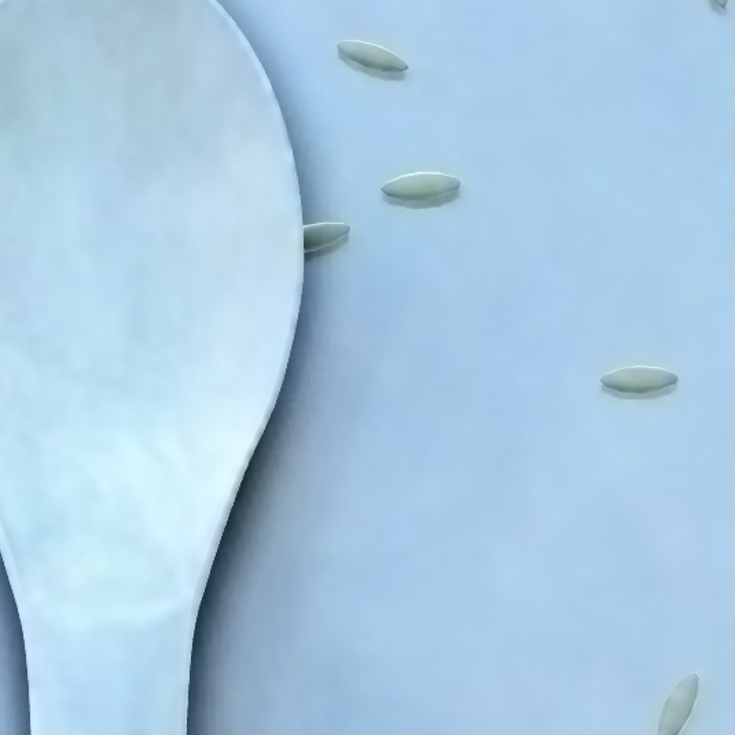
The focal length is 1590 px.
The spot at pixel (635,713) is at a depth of 144 millimetres.
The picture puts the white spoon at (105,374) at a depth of 143 millimetres.
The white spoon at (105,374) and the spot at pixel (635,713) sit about 57 millimetres from each other.
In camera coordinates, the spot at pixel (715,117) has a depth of 162 millimetres.
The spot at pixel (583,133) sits 160 millimetres from the camera.
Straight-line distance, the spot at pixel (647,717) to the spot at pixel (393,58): 68 millimetres.
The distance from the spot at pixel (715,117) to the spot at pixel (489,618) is 55 millimetres.
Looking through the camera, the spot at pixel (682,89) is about 163 millimetres away.
